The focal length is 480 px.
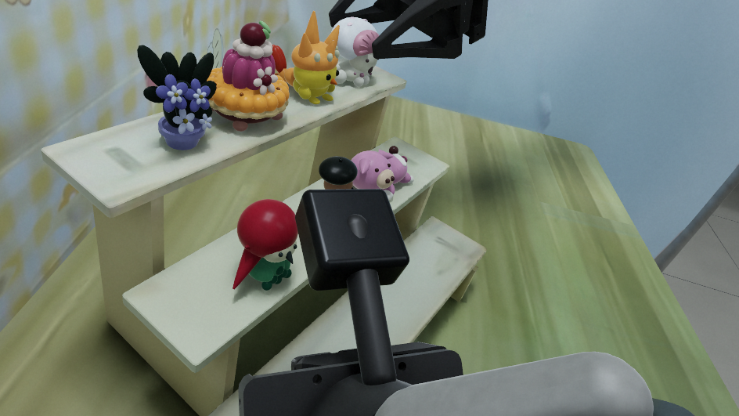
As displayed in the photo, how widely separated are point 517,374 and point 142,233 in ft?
0.704

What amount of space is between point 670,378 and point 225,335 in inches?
16.45

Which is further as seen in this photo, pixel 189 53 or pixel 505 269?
pixel 505 269

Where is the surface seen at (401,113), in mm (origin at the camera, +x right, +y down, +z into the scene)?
(49, -152, 773)

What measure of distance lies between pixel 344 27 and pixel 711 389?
18.06 inches

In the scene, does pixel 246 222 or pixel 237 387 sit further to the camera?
pixel 237 387

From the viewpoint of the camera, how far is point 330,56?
0.343m

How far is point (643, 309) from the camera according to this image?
537mm

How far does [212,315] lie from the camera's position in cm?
26.2

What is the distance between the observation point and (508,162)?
0.726 metres

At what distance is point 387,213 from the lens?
0.221 metres

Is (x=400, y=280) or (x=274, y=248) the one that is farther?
(x=400, y=280)

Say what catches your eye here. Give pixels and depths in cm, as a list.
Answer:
- boy figurine (342, 177): 30.9 cm
- spiky crowned figurine (319, 59): 33.8 cm
- red headed figurine (264, 217): 26.0 cm

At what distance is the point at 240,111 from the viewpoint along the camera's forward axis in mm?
294

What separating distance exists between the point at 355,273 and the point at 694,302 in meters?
2.029

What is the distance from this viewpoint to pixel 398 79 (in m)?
0.441

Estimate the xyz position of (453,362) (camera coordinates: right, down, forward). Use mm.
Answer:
(38, 71, 231)

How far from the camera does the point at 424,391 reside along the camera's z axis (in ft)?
0.516
